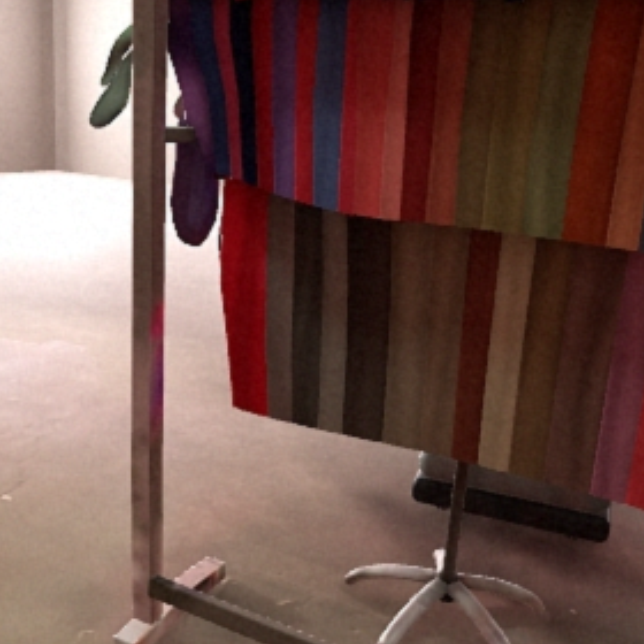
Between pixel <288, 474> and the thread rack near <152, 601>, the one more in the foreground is the thread rack near <152, 601>.
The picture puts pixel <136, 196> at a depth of 1.31 m.
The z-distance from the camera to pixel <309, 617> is 1.66 m.
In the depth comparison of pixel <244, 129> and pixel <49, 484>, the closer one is pixel <244, 129>.
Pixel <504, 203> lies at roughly 1.16 m from the camera.
